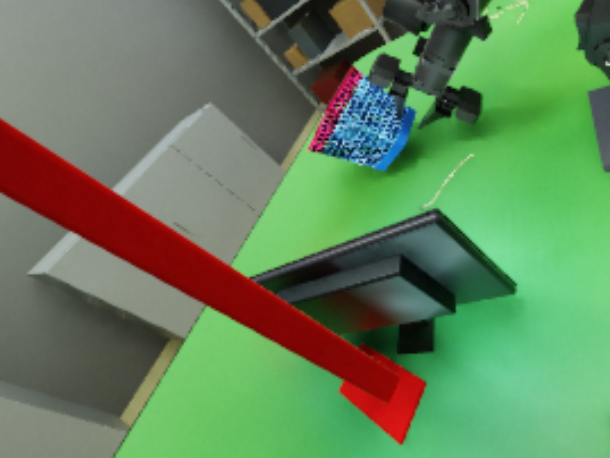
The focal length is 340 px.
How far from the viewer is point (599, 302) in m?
0.27

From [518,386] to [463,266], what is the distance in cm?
11.4

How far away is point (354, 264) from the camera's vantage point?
0.33 metres

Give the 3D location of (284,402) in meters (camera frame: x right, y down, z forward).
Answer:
(-0.007, 0.200, 0.498)

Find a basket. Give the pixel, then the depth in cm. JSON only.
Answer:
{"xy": [386, 141], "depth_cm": 54.2}

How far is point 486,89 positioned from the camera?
0.53 m

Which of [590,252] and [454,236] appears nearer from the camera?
[454,236]

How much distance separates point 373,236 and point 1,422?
197.0 cm

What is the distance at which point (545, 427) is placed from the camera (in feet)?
0.89

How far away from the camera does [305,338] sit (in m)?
0.31

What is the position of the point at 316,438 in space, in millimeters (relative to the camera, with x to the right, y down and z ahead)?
(28, 213, 435)

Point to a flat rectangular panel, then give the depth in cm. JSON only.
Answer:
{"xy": [445, 277], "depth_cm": 31.1}

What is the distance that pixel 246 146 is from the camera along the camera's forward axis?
241.8 cm

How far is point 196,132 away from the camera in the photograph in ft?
7.25

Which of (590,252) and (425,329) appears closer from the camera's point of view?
(590,252)

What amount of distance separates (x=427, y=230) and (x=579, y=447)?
19.2 cm

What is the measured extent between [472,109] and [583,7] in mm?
214

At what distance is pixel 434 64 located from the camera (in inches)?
16.10
